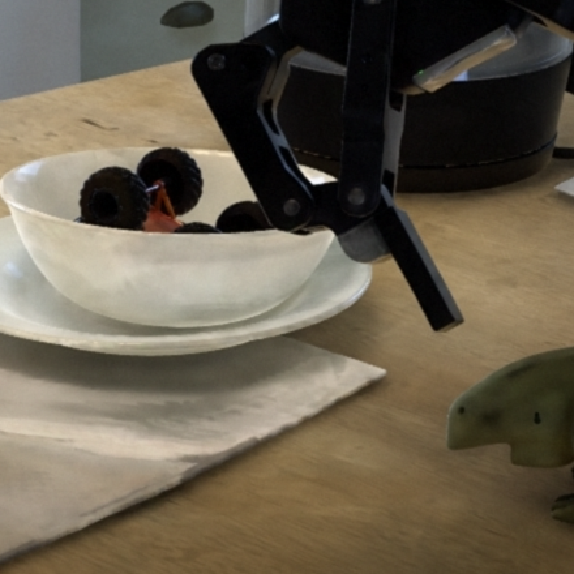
closest between the surface at x=196, y=440 and the surface at x=321, y=227:
The surface at x=321, y=227.
closest between the white bowl located at x=206, y=271 and the surface at x=151, y=538:
The surface at x=151, y=538.
closest between the surface at x=291, y=162 and the surface at x=50, y=241:
The surface at x=291, y=162.
the surface at x=358, y=547 camera range:
76.8cm.
